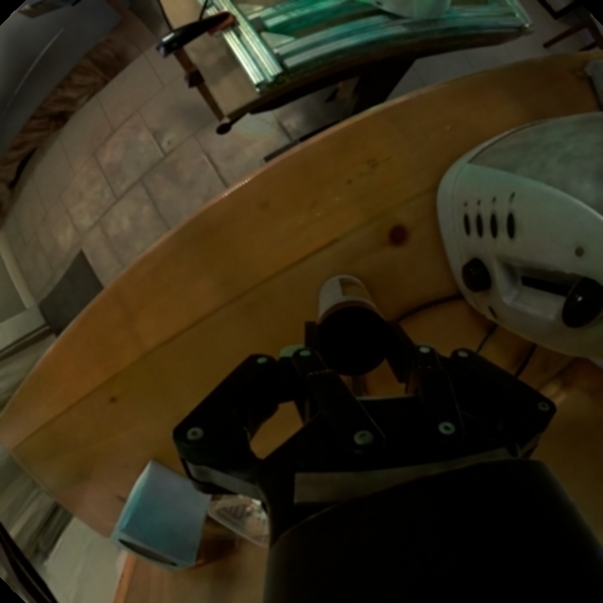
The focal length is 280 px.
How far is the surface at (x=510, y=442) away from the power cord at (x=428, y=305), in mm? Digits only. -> 186
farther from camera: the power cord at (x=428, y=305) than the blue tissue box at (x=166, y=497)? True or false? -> false
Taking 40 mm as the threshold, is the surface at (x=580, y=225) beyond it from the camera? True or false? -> true
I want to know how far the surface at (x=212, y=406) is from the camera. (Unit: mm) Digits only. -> 86
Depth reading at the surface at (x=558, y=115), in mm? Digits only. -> 171
